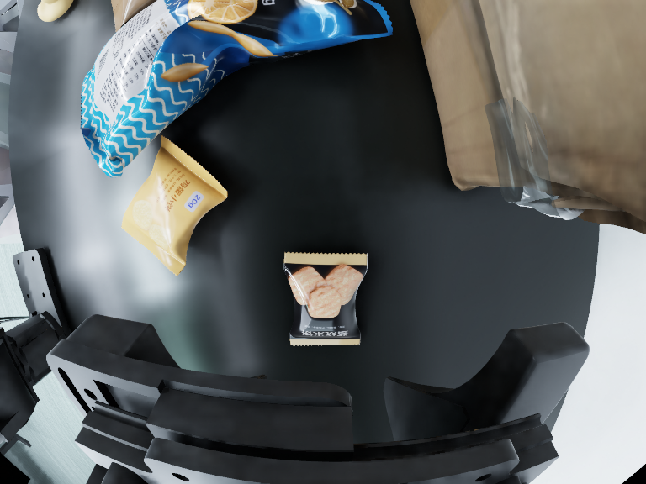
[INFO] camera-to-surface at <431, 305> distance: 21.1 centimeters
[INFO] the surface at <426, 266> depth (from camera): 20.4 centimeters
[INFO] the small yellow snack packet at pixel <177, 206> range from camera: 16.7 centimeters
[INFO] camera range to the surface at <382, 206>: 19.5 centimeters
